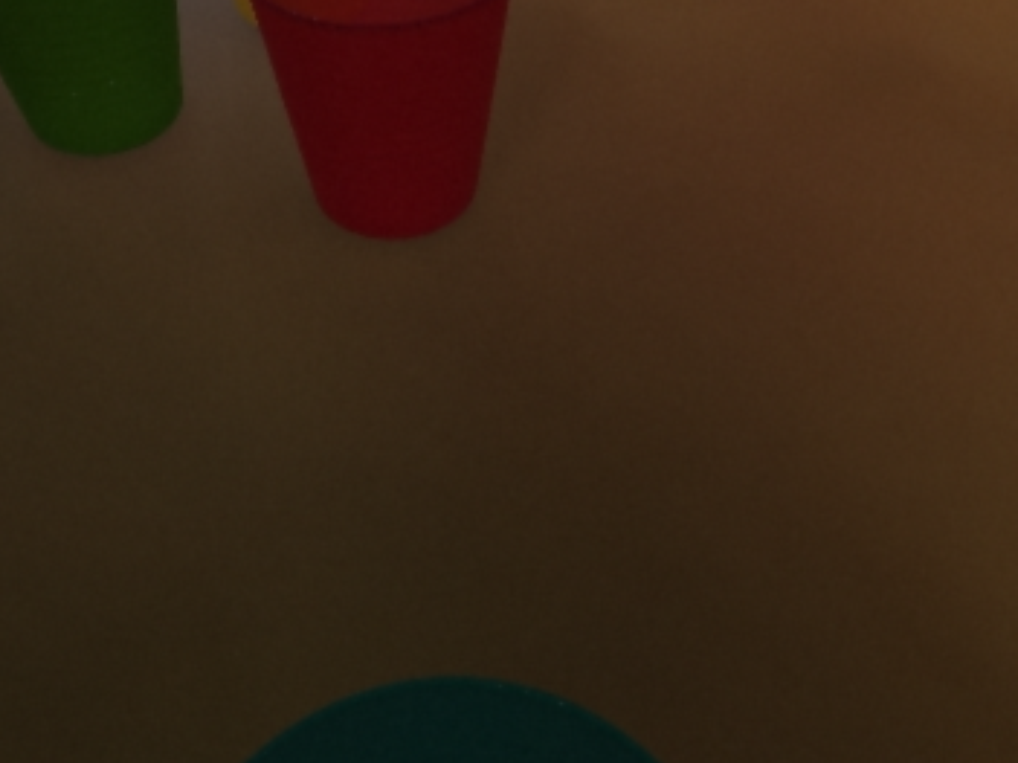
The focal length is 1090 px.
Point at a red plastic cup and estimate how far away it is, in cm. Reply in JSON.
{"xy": [424, 13], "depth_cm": 34.2}
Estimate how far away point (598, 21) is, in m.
0.426
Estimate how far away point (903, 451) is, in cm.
28.3
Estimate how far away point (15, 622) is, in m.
0.250
